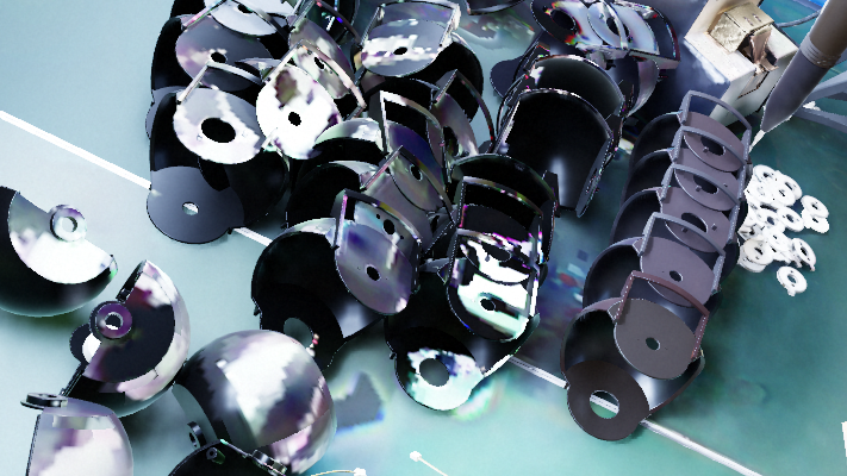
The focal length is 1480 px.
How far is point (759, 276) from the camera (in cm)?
119.6
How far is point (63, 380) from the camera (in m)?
0.832
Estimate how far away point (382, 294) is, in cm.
86.3
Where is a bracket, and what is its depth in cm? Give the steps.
Location: (485, 332)
Opposite edges: (397, 378), (523, 253)
Apparent span = √((523 - 397)² + (378 - 253)²) = 177 px
Actual span ≈ 11.2 cm
Distance = focal length · actual span / apparent span = 1480 · 11.2 / 177 = 93.6 cm
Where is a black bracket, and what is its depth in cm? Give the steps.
Location: (617, 363)
Opposite edges: (567, 403), (696, 299)
Apparent span = √((696 - 567)² + (403 - 299)²) = 166 px
Actual span ≈ 11.3 cm
Distance = focal length · actual span / apparent span = 1480 · 11.3 / 166 = 100.7 cm
